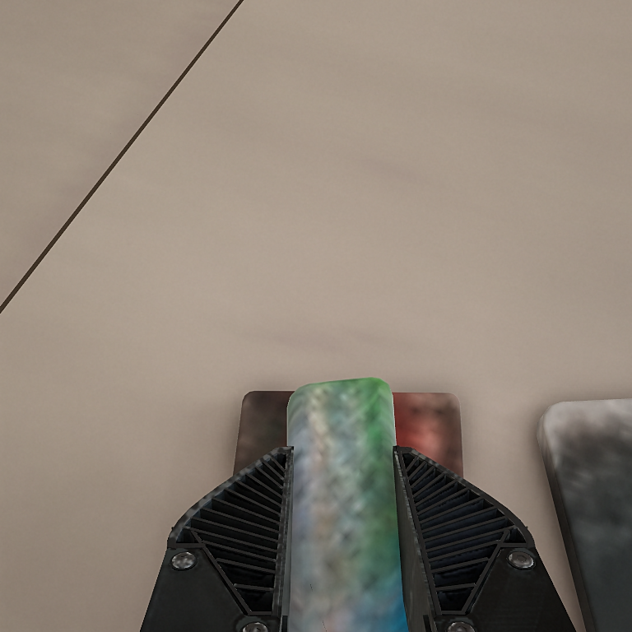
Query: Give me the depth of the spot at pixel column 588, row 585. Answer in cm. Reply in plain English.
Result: From the lens, the spot at pixel column 588, row 585 is about 20.7 cm away.
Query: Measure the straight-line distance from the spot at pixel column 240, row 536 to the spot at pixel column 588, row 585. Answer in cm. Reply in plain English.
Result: In the real scene, the spot at pixel column 240, row 536 and the spot at pixel column 588, row 585 are separated by 12.6 cm, point to point.
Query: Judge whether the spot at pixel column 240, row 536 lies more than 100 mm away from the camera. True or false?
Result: True
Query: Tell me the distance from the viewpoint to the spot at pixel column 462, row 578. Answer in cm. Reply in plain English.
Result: The range from the camera to the spot at pixel column 462, row 578 is 13.1 cm.
